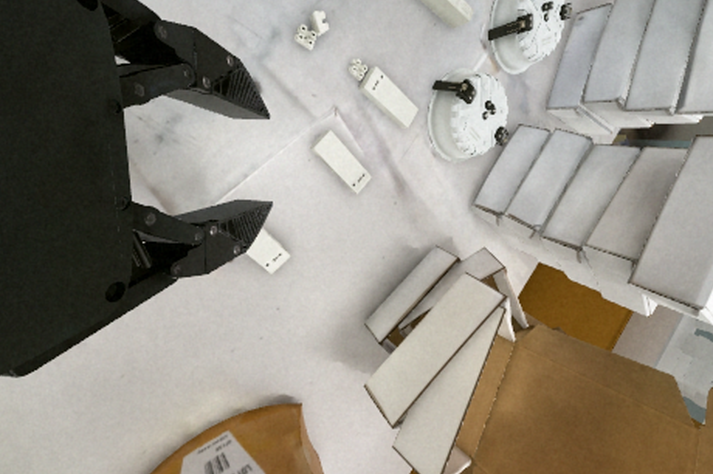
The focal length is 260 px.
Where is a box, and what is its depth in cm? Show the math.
Location: (468, 291)
Edge pixels: (376, 405), (494, 288)
Span in pixels = √((494 - 376)² + (405 - 288)²) = 166 px
Actual span ≈ 20.9 cm
Depth = focal length · actual span / span in pixels = 260 · 20.9 / 166 = 32.7 cm
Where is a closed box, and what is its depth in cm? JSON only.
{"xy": [710, 206], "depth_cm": 30.4}
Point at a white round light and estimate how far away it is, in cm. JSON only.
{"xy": [526, 16], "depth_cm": 42.7}
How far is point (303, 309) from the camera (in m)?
0.416
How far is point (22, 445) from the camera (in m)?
0.287
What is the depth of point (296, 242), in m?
0.386
